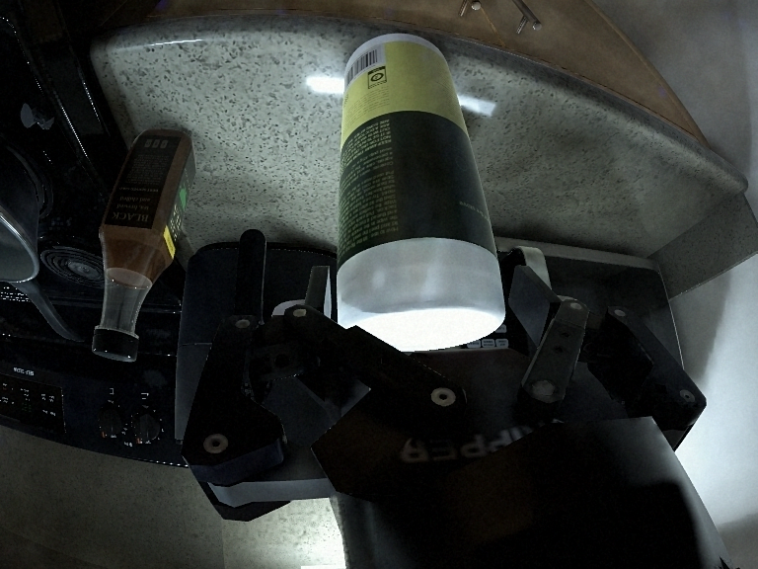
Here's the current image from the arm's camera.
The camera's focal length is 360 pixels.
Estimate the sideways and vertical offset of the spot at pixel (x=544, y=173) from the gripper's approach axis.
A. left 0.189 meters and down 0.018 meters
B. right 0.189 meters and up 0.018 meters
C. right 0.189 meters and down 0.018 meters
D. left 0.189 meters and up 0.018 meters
B
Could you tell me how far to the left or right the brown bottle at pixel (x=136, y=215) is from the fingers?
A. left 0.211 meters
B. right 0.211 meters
A
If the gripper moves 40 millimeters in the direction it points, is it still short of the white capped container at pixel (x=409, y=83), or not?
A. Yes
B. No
A
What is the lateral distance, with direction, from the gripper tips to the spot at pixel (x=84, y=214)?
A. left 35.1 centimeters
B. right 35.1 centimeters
A
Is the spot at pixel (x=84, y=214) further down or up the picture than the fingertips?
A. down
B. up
B
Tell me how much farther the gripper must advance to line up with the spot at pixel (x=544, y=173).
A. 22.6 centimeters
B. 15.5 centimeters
A
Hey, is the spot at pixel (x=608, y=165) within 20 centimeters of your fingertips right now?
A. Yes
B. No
B
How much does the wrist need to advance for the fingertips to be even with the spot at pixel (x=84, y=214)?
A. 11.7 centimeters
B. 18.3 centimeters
B
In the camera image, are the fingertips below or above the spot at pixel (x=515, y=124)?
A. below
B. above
A
